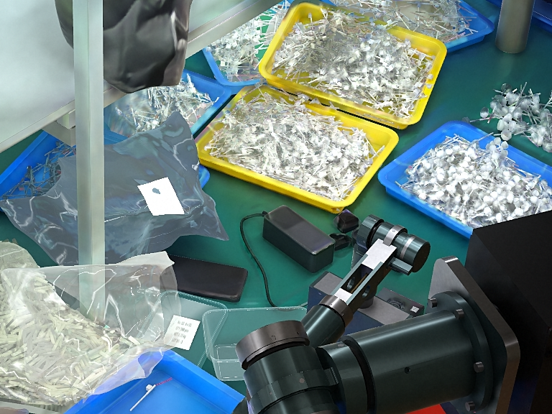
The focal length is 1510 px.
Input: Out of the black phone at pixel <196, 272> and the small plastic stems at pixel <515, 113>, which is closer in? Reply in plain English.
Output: Between the black phone at pixel <196, 272> and the small plastic stems at pixel <515, 113>, the one closer to the camera is the black phone.
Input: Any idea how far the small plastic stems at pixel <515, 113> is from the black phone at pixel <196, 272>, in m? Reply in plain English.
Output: The 3D distance between the small plastic stems at pixel <515, 113> and the black phone at pixel <196, 272> comes to 0.76 m.
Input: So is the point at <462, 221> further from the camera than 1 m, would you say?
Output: yes
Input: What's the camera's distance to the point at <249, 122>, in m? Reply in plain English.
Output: The depth at the point at <249, 122> is 2.78 m.
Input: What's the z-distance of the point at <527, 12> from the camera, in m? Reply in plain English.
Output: Measured from the camera, the point at <527, 12> is 3.02 m away.
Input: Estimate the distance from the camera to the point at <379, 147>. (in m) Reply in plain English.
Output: From the lens, the point at <379, 147> is about 2.80 m away.
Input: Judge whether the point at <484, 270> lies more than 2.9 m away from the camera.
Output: no
